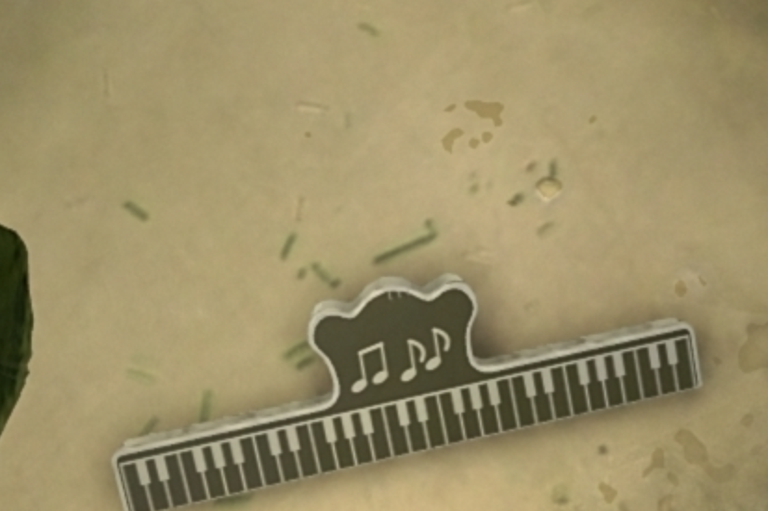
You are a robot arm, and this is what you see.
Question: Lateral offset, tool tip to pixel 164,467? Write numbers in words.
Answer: Left seven centimetres.

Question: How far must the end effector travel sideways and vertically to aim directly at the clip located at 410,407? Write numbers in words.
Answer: Left one centimetre, down fifteen centimetres.

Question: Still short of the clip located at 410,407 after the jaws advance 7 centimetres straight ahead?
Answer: Yes.

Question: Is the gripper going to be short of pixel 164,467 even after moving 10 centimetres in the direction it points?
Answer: Yes.

